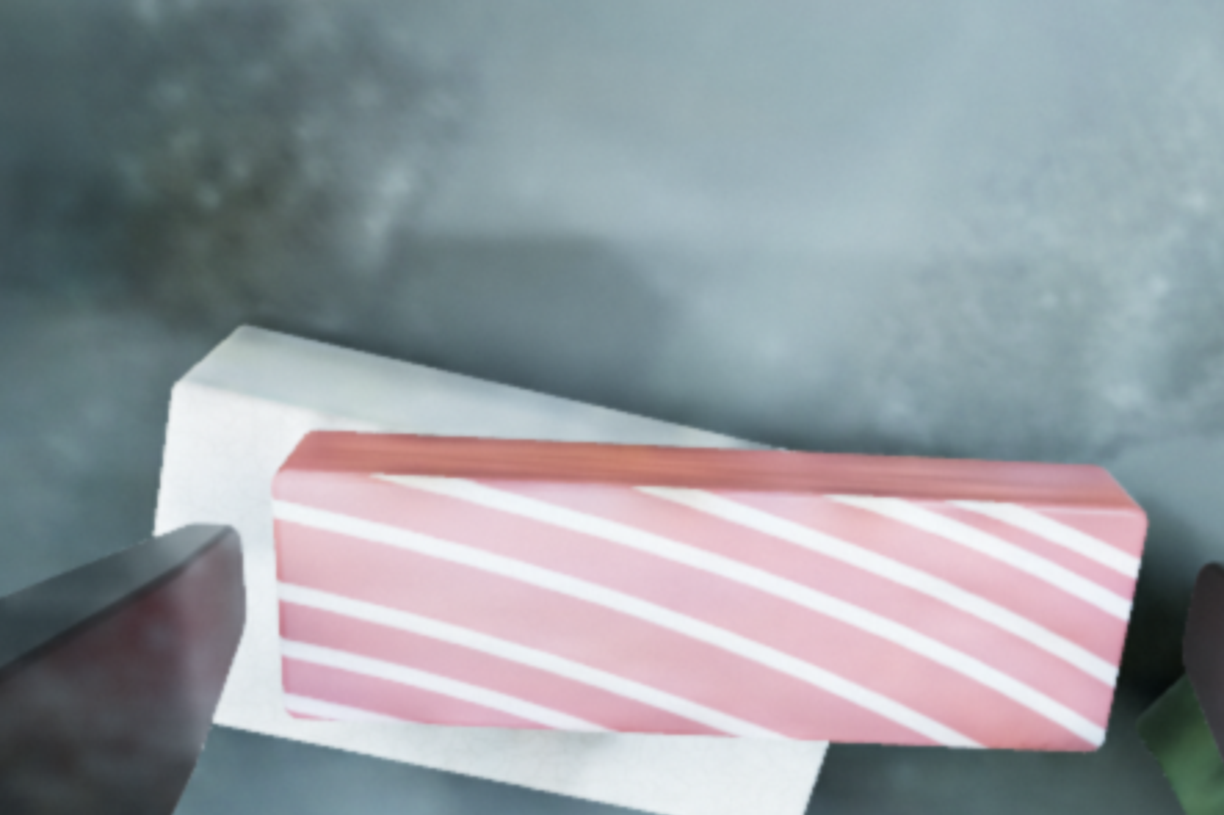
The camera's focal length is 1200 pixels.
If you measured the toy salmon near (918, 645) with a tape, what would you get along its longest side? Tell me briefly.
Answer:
About 7.5 cm, I think.
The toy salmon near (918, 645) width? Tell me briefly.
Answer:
2.6 cm
